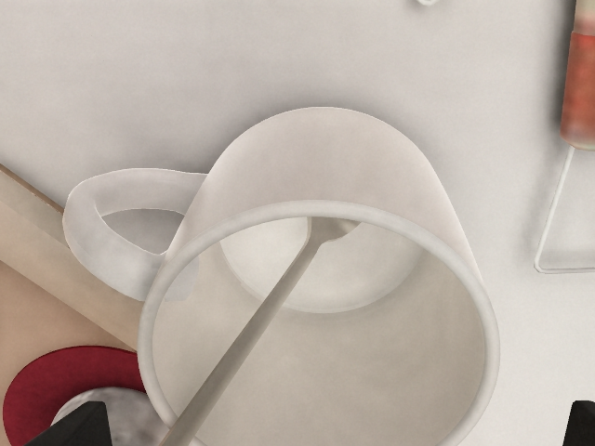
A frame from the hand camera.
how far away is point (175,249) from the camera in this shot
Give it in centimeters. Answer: 17 cm.
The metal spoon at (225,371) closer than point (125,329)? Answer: Yep.
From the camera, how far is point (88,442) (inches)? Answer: 4 in.
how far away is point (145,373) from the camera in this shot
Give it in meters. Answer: 0.18 m.
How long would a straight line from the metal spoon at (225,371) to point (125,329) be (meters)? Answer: 0.08 m.
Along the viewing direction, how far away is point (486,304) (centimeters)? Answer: 16 cm.
